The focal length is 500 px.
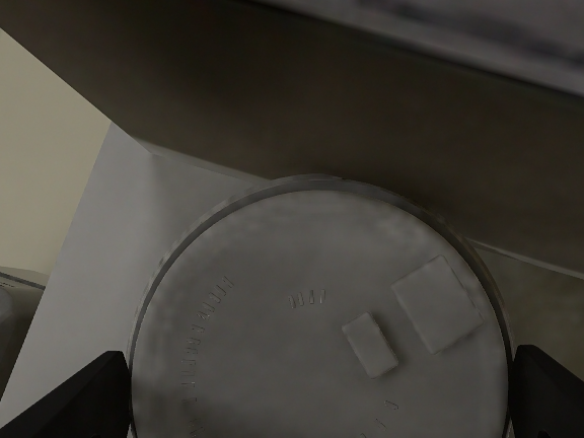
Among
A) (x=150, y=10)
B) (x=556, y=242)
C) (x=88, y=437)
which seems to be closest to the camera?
(x=150, y=10)

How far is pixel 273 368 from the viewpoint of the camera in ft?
0.299

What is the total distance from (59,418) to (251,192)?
0.179 ft

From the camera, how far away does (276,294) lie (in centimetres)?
9.3

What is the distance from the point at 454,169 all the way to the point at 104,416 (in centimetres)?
7.6

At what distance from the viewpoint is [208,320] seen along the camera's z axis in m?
0.094

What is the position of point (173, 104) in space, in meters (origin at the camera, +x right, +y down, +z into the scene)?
(-0.023, -0.022, 0.099)

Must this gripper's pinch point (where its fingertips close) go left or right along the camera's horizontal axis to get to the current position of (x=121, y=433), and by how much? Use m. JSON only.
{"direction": "left", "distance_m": 0.038}

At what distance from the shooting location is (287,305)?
93 mm

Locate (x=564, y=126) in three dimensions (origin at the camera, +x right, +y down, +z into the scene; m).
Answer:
(0.032, -0.011, 0.057)

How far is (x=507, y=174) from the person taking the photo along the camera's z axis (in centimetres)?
7.8

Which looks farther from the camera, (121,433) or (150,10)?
(121,433)

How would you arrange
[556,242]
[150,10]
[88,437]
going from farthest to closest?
[556,242] → [88,437] → [150,10]

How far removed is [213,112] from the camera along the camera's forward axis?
95mm

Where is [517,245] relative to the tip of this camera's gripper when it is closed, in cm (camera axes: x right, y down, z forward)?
(5.3, -2.3, 2.4)

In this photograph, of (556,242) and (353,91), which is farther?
(556,242)

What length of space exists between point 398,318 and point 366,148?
0.032m

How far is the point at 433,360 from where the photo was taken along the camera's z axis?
0.089 m

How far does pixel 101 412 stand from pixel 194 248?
0.107 feet

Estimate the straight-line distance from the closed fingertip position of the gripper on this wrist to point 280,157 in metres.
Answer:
0.047

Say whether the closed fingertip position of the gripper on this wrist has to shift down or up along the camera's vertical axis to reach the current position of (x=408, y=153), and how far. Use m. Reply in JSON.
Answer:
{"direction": "up", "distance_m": 0.041}

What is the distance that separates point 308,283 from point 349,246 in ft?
0.034

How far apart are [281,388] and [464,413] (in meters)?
0.033

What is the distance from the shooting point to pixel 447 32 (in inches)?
1.85

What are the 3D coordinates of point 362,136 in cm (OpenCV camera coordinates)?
(1.2, -1.4, 8.2)

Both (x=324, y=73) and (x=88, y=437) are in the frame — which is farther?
(x=88, y=437)

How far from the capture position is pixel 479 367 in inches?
3.47
